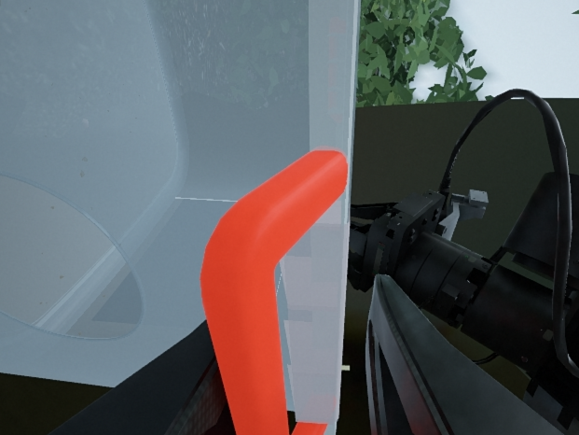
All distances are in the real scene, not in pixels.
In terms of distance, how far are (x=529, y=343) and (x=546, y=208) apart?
3.39 inches

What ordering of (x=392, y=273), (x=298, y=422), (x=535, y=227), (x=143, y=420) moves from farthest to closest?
(x=392, y=273) > (x=535, y=227) > (x=298, y=422) > (x=143, y=420)

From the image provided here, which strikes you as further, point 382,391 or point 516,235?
point 516,235

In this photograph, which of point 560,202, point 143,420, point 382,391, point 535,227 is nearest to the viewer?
point 143,420

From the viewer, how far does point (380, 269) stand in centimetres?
26.7

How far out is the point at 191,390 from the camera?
0.052m

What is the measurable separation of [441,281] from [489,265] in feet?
0.113

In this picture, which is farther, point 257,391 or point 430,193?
point 430,193

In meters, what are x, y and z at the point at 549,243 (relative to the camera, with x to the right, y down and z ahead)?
(0.163, 0.016, 0.214)

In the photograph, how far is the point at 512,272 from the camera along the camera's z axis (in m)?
0.239

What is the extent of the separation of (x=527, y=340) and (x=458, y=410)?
213 millimetres

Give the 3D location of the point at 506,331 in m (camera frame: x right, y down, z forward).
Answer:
(0.139, 0.073, 0.219)

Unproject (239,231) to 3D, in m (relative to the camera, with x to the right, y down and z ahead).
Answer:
(-0.006, 0.002, 0.046)

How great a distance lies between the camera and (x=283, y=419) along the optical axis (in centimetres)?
7.0

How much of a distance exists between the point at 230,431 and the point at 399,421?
38mm

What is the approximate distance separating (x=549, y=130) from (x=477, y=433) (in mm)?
176

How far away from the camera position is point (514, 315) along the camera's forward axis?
8.53 inches

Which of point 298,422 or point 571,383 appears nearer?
point 298,422

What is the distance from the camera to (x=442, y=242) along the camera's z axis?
0.859 ft

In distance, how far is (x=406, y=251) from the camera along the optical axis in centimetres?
26.2

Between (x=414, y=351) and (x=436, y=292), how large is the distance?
206 mm

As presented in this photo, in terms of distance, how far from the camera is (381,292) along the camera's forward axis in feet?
0.278

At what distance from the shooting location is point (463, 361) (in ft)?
0.186
